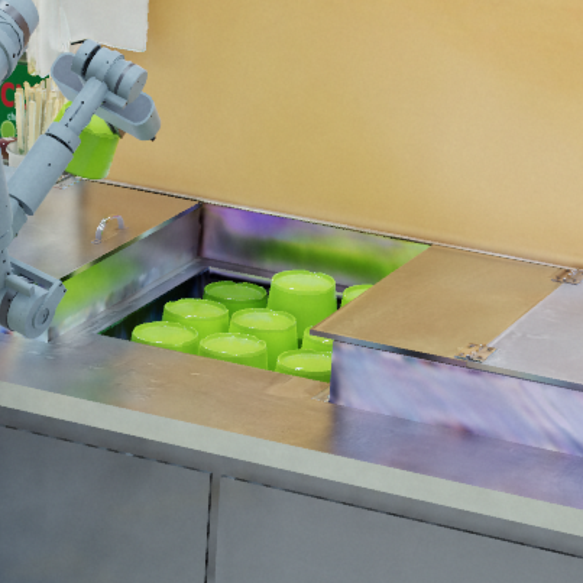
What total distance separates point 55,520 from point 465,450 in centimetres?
58.2

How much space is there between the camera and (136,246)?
4241 millimetres

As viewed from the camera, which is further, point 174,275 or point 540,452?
point 174,275

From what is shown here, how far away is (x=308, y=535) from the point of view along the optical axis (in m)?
3.76

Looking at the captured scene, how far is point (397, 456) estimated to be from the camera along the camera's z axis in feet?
12.17

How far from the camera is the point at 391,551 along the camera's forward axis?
3.72 meters

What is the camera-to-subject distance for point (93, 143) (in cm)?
418.3

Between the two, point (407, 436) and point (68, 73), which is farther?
point (68, 73)

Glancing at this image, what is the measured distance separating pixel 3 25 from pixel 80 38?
0.92 meters

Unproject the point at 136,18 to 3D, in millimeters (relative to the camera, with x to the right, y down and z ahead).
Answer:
(-232, -409, 4345)

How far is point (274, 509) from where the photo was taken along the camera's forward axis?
148.64 inches

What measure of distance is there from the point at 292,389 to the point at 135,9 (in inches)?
29.15

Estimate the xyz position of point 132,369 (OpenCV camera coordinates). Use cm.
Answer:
(-21.7, 10.6, 395.5)

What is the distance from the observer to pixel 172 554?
12.666 ft

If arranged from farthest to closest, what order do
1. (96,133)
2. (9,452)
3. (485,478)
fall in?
(96,133), (9,452), (485,478)

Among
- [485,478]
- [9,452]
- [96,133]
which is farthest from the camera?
[96,133]

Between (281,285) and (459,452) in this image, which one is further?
(281,285)

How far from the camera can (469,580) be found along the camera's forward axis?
12.081ft

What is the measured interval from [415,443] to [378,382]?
0.400 feet

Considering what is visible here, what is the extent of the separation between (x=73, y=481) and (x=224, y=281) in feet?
1.86

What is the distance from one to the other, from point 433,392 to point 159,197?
0.76m

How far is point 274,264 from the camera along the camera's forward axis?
14.402ft

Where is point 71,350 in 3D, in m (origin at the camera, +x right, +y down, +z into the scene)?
(-0.304, 0.082, 4.012)
